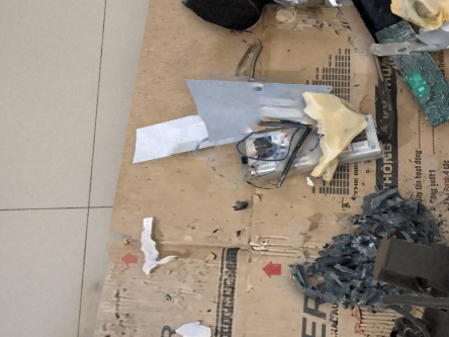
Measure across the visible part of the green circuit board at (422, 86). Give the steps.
Physical size ≈ 6.7 cm
Endpoints: (412, 93), (442, 74)
Apparent size = sqrt((442 - 412)^2 + (93 - 74)^2) = 36 px
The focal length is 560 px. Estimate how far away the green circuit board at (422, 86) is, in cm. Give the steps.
Depth = focal length * physical size / apparent size = 560 * 6.7 / 36 = 104.2 cm
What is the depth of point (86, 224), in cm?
95.6
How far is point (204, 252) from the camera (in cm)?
93.0
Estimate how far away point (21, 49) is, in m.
1.066
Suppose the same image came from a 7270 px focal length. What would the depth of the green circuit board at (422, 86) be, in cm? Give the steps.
Depth = focal length * physical size / apparent size = 7270 * 6.7 / 36 = 1353.0 cm
